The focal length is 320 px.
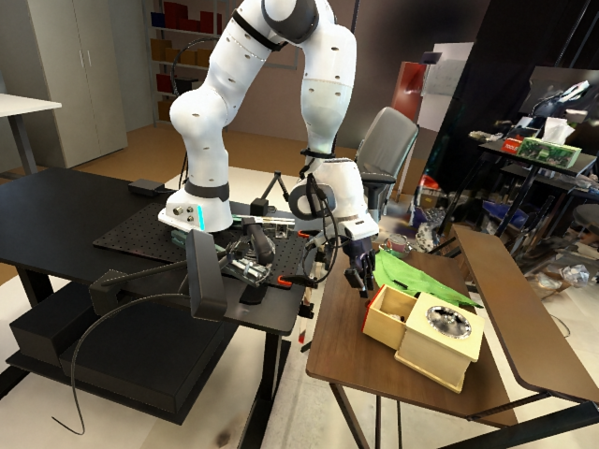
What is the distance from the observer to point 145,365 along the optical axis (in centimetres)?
114.1

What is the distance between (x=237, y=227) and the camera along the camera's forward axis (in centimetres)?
108.8

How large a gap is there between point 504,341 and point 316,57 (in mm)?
707

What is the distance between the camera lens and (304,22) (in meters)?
0.607

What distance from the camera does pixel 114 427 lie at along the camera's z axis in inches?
48.26

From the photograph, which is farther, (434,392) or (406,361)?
(406,361)

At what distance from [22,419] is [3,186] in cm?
88.8

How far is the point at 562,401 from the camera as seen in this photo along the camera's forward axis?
1498 mm

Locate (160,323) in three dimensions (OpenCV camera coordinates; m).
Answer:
(-0.569, 0.404, 1.312)

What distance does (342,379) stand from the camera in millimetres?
701

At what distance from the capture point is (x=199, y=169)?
868 mm

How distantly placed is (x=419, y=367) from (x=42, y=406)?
1.454m

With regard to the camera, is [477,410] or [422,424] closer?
[477,410]

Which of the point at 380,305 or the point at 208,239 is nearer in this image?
the point at 208,239

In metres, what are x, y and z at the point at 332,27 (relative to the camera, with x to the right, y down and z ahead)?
(0.066, -0.389, 0.633)

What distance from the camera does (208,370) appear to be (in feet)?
4.136

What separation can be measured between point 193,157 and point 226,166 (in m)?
0.096
